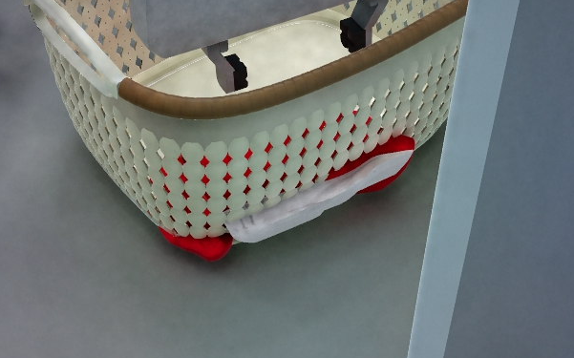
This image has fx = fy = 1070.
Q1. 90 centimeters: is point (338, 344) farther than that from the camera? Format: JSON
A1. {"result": false}

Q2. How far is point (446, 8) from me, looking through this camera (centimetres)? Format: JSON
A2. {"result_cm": 63.2}

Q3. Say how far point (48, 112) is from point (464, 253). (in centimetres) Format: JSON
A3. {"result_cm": 54.6}

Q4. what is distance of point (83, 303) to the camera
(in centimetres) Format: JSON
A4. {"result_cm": 66.9}

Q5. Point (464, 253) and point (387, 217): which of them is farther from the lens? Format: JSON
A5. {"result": "point (387, 217)"}

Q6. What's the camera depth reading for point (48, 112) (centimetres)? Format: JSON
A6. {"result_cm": 79.0}

